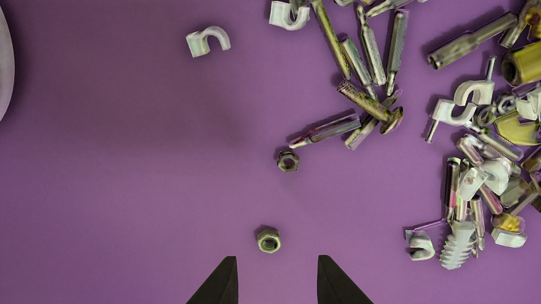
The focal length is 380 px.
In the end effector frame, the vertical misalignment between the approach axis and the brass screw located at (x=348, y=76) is 1.8 inches up.
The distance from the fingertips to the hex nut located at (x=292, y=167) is 2.0 inches.
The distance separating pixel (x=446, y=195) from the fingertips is 3.5 inches.
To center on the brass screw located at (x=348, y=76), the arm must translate right.
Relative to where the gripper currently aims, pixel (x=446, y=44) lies 2.3 inches right and 2.3 inches up.
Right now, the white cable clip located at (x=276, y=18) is 3.2 inches from the gripper tips.
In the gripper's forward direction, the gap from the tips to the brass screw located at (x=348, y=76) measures 2.0 inches.
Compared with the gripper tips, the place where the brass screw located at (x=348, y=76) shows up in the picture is higher.
